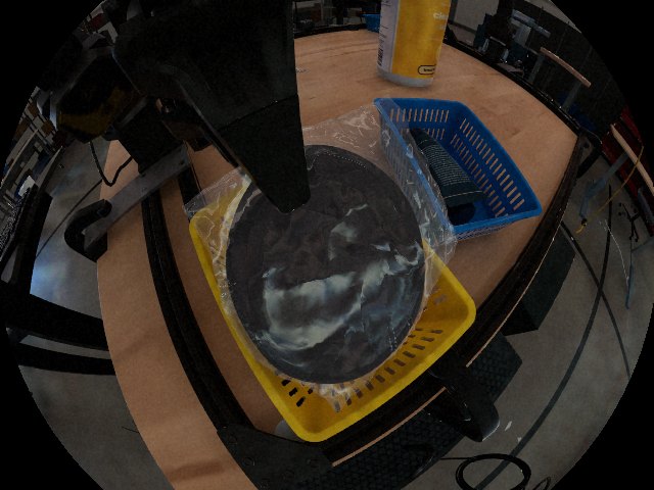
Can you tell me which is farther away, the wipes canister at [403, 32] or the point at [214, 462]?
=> The wipes canister at [403, 32]
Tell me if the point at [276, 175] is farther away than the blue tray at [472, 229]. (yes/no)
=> No
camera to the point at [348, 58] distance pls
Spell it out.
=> Three hundred sixty-seven millimetres
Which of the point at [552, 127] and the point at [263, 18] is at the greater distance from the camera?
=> The point at [552, 127]
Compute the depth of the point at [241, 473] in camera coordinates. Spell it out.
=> One hundred seven millimetres
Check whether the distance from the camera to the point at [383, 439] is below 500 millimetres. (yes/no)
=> Yes
